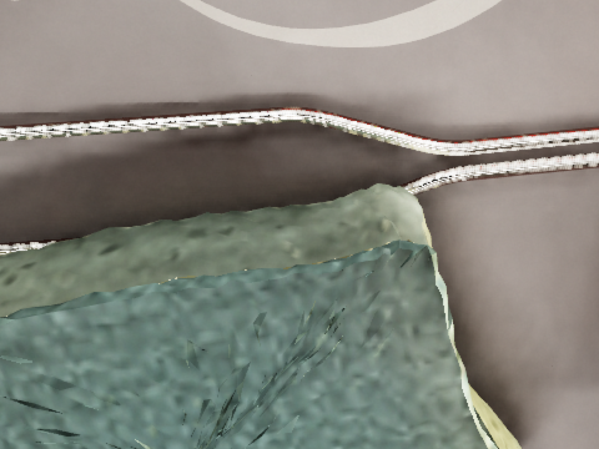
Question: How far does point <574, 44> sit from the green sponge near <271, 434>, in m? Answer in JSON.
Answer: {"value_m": 0.049}

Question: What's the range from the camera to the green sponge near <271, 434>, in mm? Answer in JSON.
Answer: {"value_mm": 100}

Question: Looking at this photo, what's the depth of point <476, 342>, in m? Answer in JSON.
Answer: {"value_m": 0.117}

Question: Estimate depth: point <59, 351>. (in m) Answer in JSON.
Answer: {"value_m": 0.096}

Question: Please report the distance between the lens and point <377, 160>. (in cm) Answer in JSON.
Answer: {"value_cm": 10.8}

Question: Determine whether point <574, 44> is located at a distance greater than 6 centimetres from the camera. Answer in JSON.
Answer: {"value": true}

